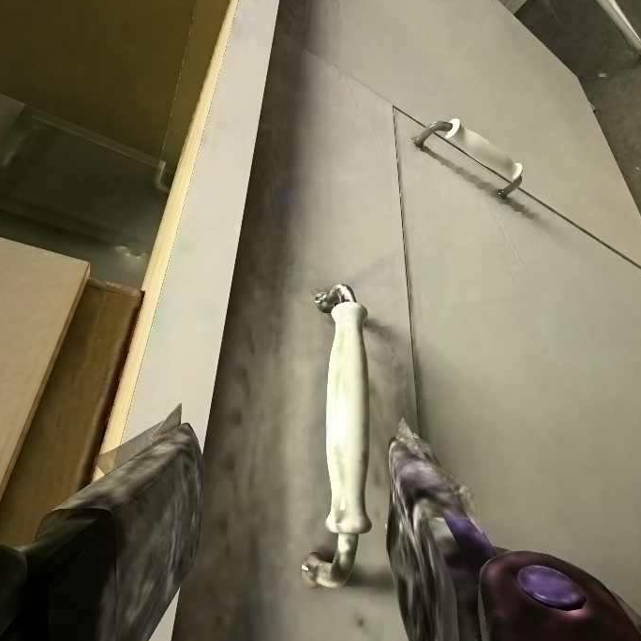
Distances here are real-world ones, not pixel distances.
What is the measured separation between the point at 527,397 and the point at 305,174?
241mm

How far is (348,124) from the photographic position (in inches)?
11.94

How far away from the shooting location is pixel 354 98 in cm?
32.3

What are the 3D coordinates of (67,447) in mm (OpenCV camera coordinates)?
(-177, 88, 270)

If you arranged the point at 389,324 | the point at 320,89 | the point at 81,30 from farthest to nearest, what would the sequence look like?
the point at 81,30 > the point at 320,89 > the point at 389,324

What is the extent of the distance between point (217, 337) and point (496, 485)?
203 mm

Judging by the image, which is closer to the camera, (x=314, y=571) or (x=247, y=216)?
(x=314, y=571)

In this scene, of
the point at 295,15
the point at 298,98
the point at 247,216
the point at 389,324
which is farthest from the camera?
the point at 295,15

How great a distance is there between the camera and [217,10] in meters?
0.525

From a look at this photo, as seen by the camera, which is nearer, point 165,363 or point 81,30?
point 165,363

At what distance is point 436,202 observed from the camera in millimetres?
333

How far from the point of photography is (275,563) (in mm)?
159

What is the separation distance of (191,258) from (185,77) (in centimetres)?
67.4

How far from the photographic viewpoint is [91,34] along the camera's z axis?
61.6 cm

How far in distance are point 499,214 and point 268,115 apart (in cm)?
26.4

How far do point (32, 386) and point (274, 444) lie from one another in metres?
0.186

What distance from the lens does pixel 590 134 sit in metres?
0.738

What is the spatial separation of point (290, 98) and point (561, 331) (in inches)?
12.96

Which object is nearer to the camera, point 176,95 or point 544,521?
point 544,521

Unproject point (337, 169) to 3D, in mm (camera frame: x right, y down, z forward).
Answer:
(13, -113, 275)

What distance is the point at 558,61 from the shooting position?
842 millimetres

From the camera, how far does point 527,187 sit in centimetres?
45.6

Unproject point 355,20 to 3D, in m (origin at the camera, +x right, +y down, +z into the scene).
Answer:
(0.037, -0.317, 0.385)
